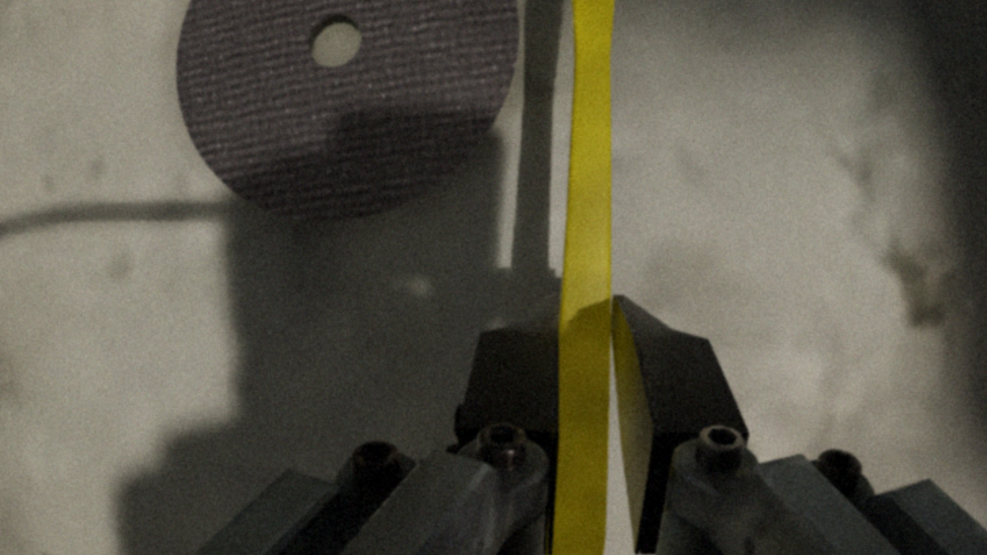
Query: In the image from the wrist camera, what shift lines the gripper up on the grey grinding disc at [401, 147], in centimetres? Roughly is fine. Just the number. Use signs: + is right and down.
Result: -5, -2
Query: How much more must the gripper move forward for its fingers to be level with the grey grinding disc, in centimetres? Roughly is fine. Just the number.
Result: 5
